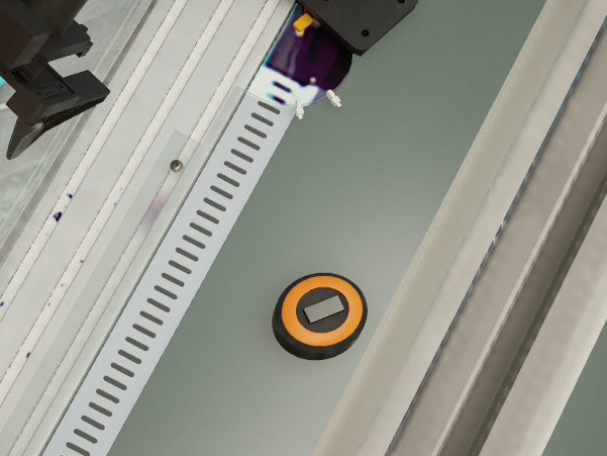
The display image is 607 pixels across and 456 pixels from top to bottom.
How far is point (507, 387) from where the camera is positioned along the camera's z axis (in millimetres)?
684

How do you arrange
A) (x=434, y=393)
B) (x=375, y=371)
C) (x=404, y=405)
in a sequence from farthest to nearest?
(x=375, y=371) > (x=404, y=405) > (x=434, y=393)

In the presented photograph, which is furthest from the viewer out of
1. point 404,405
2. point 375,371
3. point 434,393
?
point 375,371

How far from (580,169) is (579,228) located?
0.055 ft

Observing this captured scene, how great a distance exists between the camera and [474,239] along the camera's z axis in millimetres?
887

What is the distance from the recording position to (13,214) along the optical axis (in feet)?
6.333

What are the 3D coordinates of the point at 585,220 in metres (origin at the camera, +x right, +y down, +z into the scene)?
(0.074, -0.002, 0.712)

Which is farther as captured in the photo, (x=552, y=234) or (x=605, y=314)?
(x=605, y=314)

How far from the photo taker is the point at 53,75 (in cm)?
163.7

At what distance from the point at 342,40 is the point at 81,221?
241 mm

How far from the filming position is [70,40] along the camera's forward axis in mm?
1643

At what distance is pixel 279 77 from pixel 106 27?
13.3cm

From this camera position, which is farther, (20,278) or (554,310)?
(20,278)

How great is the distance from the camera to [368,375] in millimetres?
926

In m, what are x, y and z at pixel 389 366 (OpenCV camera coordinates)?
(0.029, 0.047, 0.928)

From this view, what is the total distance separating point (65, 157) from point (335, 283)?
221mm

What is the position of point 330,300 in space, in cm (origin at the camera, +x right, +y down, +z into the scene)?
(1.9, 5.1, 191.2)

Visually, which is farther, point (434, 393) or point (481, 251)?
point (481, 251)

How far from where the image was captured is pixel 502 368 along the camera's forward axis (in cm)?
69.4

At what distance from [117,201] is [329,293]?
0.555ft

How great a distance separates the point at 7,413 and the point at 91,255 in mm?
132

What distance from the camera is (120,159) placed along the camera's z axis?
1.961m

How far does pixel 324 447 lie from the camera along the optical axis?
3.001ft
